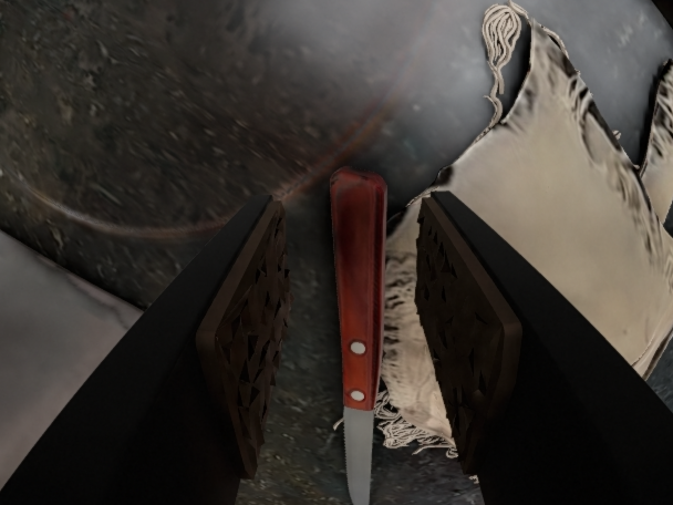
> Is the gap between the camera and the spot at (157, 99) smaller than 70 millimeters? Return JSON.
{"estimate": false}
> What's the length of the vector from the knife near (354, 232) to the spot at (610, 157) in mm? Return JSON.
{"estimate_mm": 86}
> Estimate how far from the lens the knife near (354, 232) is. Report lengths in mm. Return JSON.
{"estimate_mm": 118}
